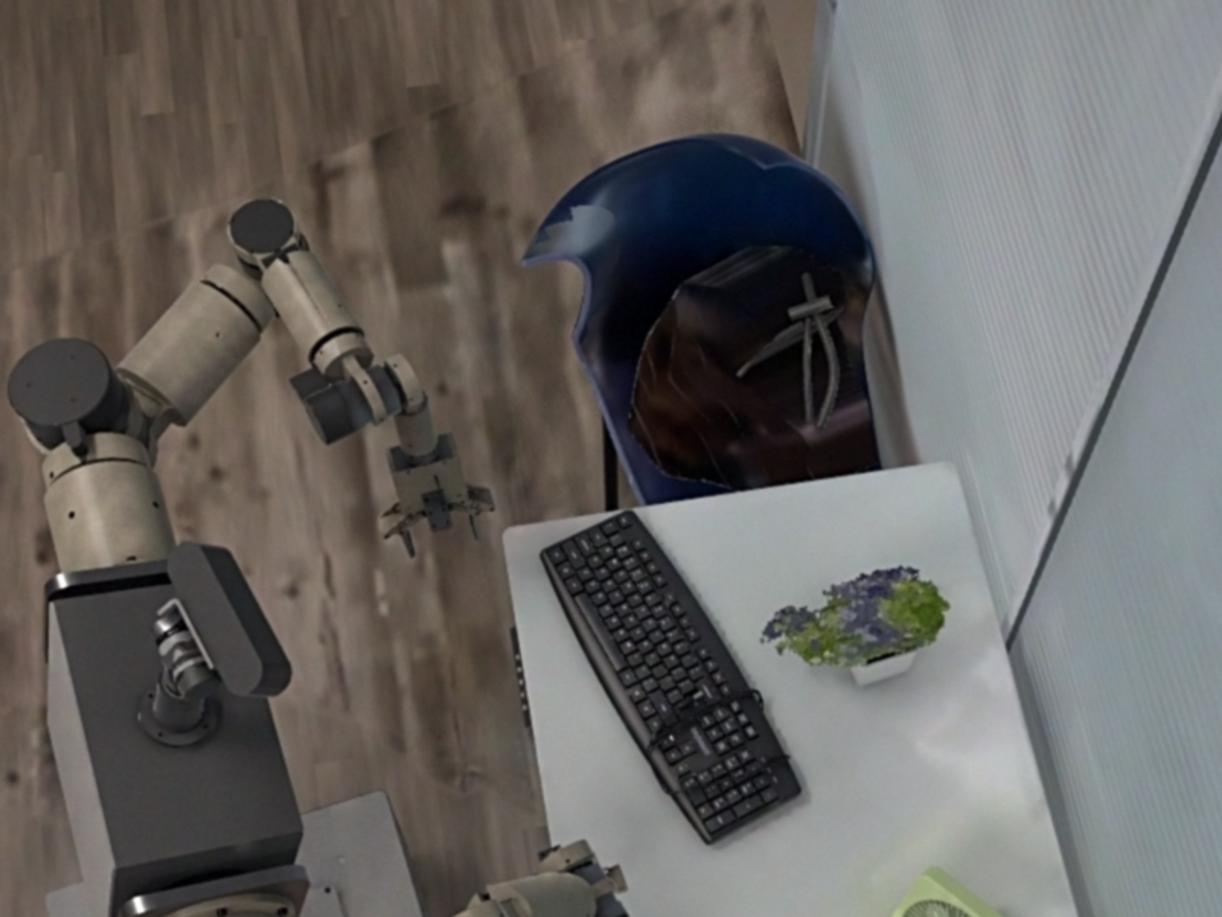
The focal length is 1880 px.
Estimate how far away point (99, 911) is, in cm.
186.1
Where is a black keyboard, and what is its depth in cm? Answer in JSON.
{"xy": [631, 643], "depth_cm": 234.6}
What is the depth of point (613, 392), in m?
3.00
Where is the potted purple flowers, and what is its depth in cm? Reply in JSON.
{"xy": [892, 635], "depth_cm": 223.8}
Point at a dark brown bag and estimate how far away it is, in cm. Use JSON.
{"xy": [754, 375], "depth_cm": 278.4}
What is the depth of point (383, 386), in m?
2.04
